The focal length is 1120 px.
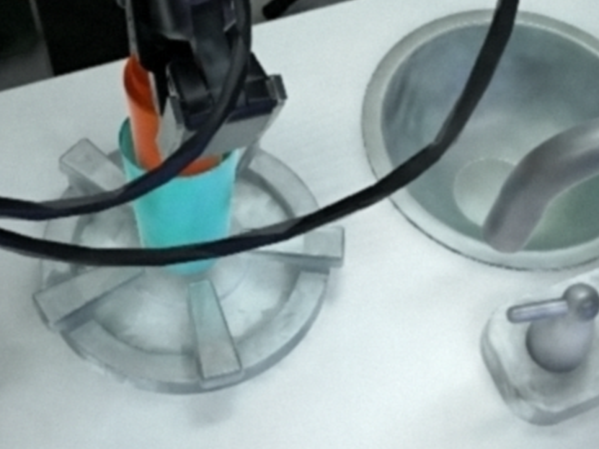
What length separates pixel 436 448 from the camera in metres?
0.490

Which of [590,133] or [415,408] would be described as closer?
[590,133]

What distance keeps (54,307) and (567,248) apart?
0.241 metres

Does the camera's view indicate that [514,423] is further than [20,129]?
No

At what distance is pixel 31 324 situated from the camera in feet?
1.684

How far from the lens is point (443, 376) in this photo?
0.508 metres

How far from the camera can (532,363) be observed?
19.54 inches

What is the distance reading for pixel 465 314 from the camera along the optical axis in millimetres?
524

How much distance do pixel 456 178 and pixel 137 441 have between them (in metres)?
0.246

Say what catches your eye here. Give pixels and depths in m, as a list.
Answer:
- faucet handle [554, 350]: 0.480 m
- sink faucet [537, 180]: 0.397 m

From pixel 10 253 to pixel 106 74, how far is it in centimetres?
11.1

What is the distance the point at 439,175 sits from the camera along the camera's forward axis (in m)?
0.631

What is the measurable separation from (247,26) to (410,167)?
52 millimetres

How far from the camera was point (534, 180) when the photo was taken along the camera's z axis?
39.7cm

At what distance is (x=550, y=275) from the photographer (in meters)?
0.536

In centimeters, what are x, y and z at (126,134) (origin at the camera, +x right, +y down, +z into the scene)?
(-7.2, -3.8, 47.5)

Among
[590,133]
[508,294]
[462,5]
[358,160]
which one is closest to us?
[590,133]

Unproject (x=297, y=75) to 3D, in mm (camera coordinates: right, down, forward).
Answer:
(-1, -78, 590)
